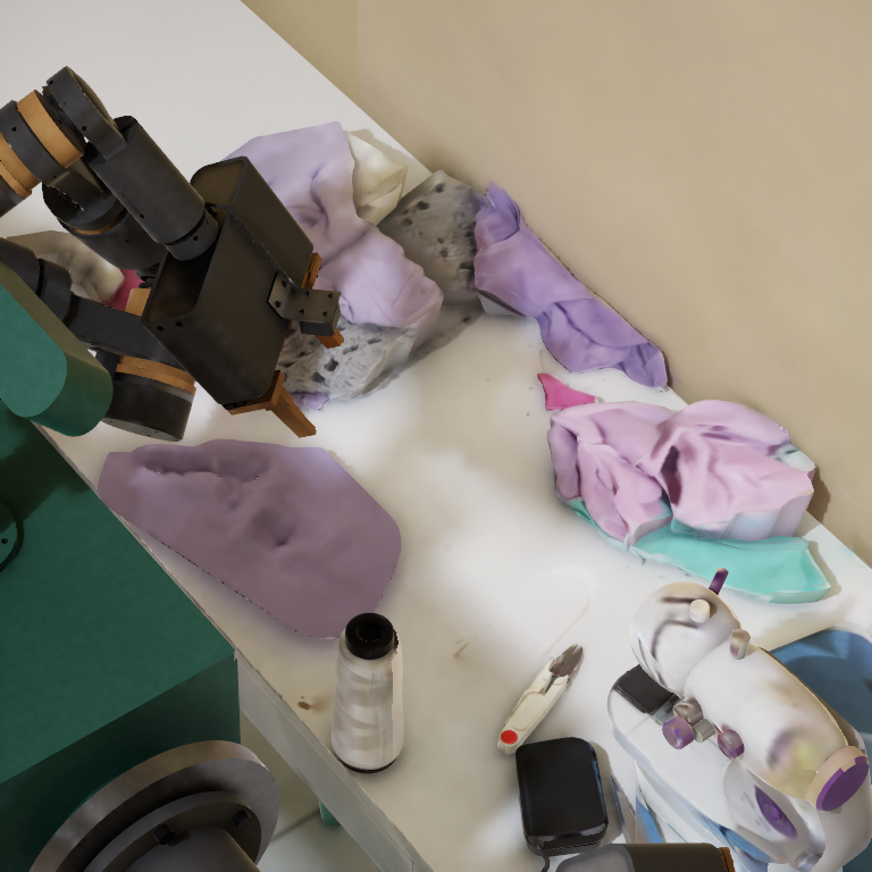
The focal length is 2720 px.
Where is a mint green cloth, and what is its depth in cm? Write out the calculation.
Location: (748, 567)
Edge pixels: (628, 552), (824, 574)
Size in the image = √((824 - 628)² + (574 - 552)²) = 197 px
Real size ≈ 15.2 cm
Depth = focal length × real size / size in the image = 2720 × 15.2 / 197 = 209.9 cm
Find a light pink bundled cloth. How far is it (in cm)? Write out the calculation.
Location: (705, 452)
Edge pixels: (556, 480), (813, 463)
Size in the image = √((813 - 556)² + (480 - 463)²) = 258 px
Real size ≈ 20.3 cm
Depth = focal length × real size / size in the image = 2720 × 20.3 / 258 = 214.0 cm
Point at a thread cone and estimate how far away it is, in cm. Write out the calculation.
Location: (363, 651)
Edge pixels: (335, 693), (401, 693)
Size in the image = 401 - 335 = 66 px
Real size ≈ 4.7 cm
Depth = focal length × real size / size in the image = 2720 × 4.7 / 66 = 193.7 cm
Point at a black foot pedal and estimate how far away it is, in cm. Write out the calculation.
Location: (567, 818)
Edge pixels: (519, 801), (602, 791)
Size in the image = √((602 - 519)² + (801 - 791)²) = 84 px
Real size ≈ 6.0 cm
Depth = focal length × real size / size in the image = 2720 × 6.0 / 84 = 194.3 cm
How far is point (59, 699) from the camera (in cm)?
148.0
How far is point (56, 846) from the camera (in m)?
1.45
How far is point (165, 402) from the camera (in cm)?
196.6
